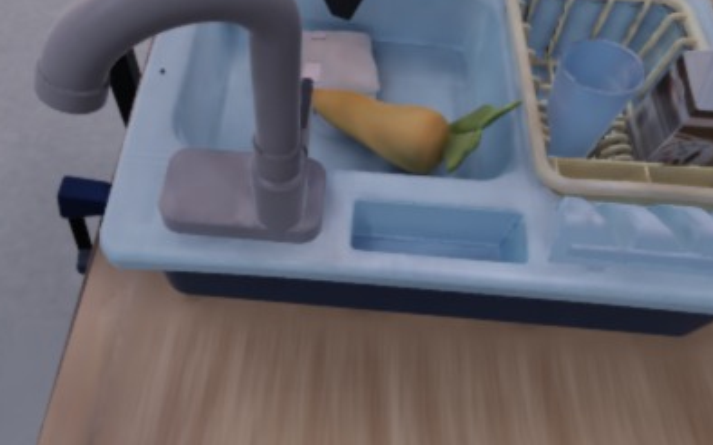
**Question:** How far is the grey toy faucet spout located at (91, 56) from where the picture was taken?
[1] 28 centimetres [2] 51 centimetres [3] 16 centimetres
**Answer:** 3

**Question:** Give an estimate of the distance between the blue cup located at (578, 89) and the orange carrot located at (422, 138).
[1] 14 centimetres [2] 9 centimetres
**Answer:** 2

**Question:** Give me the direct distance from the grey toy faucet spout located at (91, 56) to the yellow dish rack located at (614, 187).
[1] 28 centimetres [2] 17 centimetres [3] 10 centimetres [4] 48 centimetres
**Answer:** 1

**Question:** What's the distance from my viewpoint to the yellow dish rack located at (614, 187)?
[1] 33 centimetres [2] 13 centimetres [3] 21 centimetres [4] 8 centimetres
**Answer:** 1

